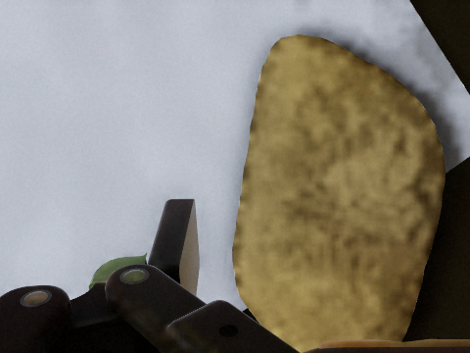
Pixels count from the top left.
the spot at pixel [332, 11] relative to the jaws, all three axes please Travel 0.3 cm to the left, 5.4 cm up and 1.9 cm forward.
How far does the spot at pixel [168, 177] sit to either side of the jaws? About 5.3 cm to the left, I think.
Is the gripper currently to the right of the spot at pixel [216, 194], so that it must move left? Yes.
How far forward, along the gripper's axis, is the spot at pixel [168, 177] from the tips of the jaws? 1.1 cm along the approach axis.
